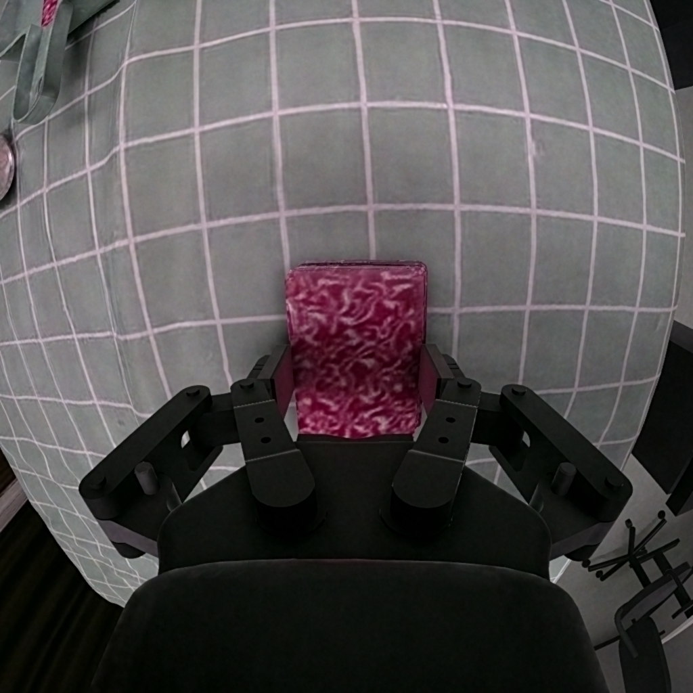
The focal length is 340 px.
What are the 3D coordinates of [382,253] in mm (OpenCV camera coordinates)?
(16, -41, 144)

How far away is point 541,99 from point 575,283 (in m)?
0.09

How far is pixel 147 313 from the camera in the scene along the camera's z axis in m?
0.15

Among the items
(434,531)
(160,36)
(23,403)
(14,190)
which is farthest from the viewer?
(23,403)

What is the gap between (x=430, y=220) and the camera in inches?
5.42

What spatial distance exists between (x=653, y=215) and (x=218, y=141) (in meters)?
0.23

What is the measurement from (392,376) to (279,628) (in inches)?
5.34

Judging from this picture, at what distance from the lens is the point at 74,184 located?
5.11 inches

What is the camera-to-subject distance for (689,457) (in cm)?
19.4

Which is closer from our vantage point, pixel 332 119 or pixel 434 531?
pixel 434 531

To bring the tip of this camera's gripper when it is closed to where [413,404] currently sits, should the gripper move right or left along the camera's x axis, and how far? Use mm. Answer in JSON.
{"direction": "right", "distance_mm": 28}

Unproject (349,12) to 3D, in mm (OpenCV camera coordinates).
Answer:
(1, -152, 100)

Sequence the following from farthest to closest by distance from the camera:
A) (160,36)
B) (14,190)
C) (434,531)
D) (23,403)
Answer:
(23,403), (14,190), (160,36), (434,531)

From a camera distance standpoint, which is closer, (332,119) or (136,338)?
(332,119)

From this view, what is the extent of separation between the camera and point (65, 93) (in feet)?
0.35

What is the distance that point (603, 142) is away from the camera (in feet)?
0.37

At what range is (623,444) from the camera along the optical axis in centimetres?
17.5

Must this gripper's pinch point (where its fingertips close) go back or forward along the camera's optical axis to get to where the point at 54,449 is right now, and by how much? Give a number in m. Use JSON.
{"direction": "forward", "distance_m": 0.050}

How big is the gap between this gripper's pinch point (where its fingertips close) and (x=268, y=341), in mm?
45

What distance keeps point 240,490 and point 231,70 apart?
0.550ft

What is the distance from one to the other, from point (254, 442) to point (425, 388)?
0.272 feet

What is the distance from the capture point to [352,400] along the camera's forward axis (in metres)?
0.16

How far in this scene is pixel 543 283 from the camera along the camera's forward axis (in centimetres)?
14.4

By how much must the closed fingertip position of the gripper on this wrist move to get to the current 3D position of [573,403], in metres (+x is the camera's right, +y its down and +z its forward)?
(0.129, 0.024, 0.012)

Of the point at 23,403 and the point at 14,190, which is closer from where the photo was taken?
the point at 14,190

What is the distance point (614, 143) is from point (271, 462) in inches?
8.14

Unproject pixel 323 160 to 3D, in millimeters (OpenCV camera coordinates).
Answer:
(-10, -80, 129)
